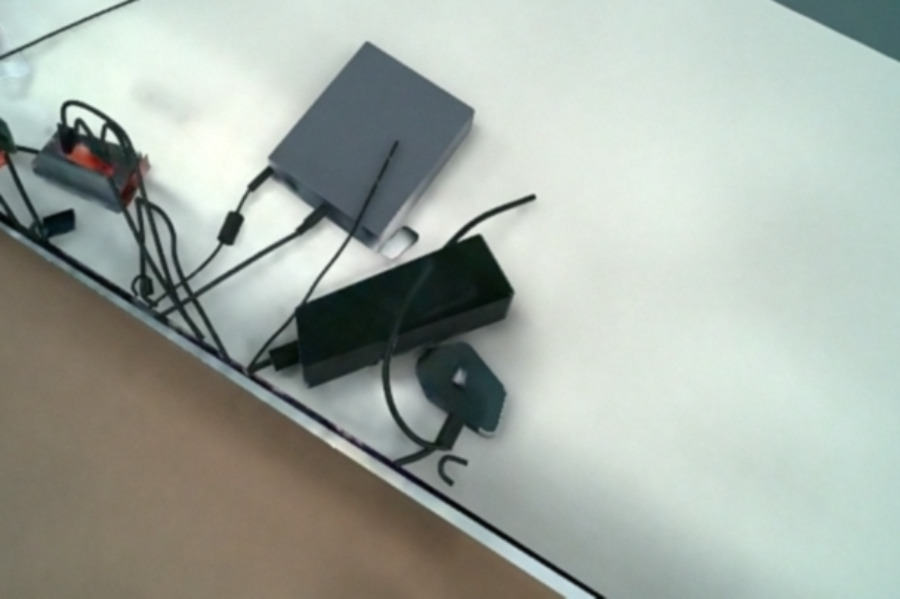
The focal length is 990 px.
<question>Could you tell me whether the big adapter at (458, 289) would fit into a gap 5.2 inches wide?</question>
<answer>yep</answer>
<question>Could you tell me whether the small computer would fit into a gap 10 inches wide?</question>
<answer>yep</answer>
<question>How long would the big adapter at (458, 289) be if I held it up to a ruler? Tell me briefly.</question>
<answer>Best guess, 9.1 inches.</answer>
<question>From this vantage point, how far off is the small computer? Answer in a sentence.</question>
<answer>Its depth is about 39.8 inches.</answer>
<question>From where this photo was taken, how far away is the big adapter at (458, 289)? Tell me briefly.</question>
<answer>Somewhere near 36.7 inches.</answer>
